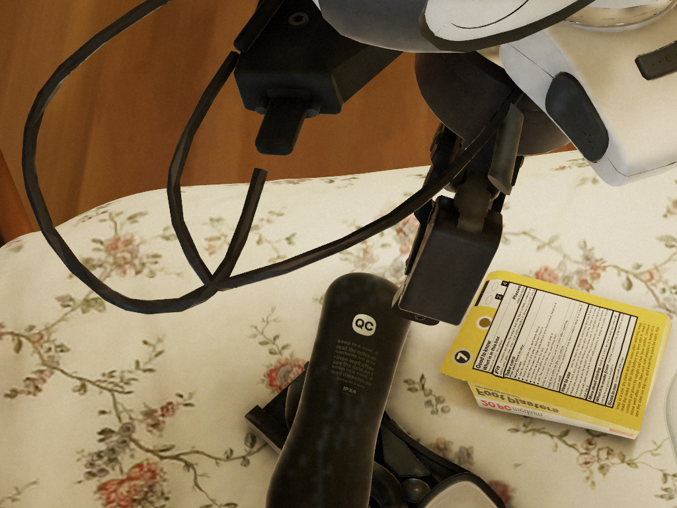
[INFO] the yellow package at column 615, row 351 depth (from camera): 91.8 centimeters.
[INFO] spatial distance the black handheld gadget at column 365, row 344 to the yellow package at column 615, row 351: 13.6 centimeters.
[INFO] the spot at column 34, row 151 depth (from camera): 59.4 centimeters.
